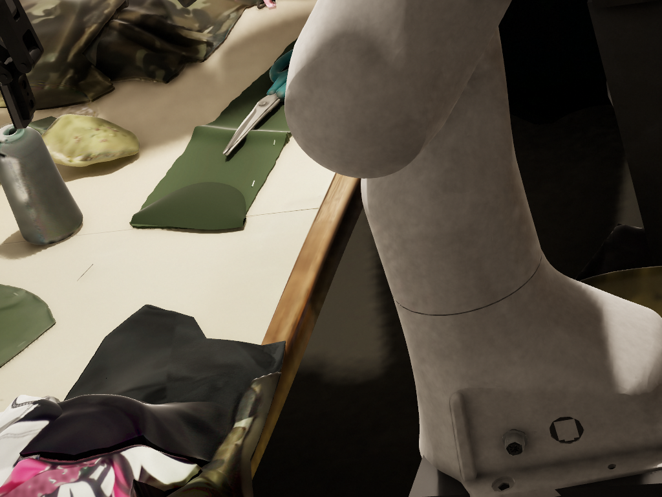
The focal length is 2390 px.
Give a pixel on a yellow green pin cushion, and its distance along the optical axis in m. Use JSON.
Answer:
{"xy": [92, 146], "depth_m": 2.317}

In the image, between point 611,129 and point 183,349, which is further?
point 611,129

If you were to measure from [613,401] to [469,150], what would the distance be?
0.203 m

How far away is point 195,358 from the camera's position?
6.499ft

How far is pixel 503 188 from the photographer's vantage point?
162.1 centimetres

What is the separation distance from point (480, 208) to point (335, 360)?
1.732 meters

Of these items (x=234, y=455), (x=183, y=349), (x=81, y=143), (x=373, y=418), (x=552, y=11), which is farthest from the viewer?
(x=552, y=11)

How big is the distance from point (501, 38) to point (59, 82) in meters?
1.136

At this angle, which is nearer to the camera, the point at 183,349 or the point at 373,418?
the point at 183,349

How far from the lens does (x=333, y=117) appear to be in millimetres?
1491

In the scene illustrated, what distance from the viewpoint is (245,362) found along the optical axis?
1957 millimetres

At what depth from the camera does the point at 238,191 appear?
2.209 metres

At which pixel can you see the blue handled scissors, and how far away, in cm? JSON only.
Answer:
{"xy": [279, 76], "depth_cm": 236.4}

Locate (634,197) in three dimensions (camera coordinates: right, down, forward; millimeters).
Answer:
(440, -74, 3471)

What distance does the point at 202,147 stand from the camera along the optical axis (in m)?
2.309

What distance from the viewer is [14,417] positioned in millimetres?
1876

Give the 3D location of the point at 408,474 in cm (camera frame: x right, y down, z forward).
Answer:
(9.9, 28.8, 306.1)

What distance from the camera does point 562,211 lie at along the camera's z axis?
3494 mm

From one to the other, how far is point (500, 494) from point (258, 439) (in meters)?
0.255
